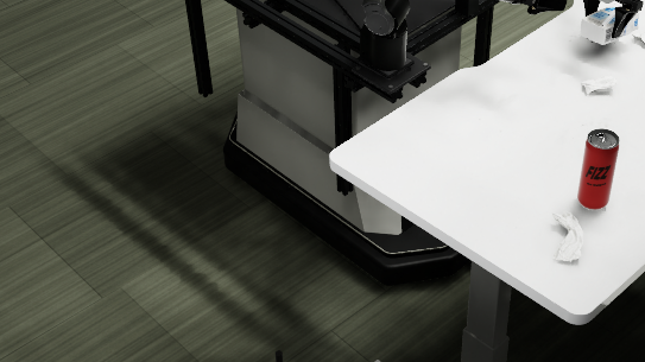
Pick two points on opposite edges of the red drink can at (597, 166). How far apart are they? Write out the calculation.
Actual size ≈ 14.8 cm
Opposite edges: (591, 209), (604, 129)
Apparent size = √((604 − 591)² + (209 − 129)²) = 81 px
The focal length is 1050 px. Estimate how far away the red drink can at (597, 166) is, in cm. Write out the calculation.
Depth = focal length × actual size ÷ apparent size = 1050 × 14.8 ÷ 81 = 191.9 cm
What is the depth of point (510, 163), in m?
1.982
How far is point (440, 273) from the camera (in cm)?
273.7
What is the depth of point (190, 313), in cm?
271.8
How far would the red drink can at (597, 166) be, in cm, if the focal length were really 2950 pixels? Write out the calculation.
Depth = focal length × actual size ÷ apparent size = 2950 × 14.8 ÷ 81 = 539.0 cm
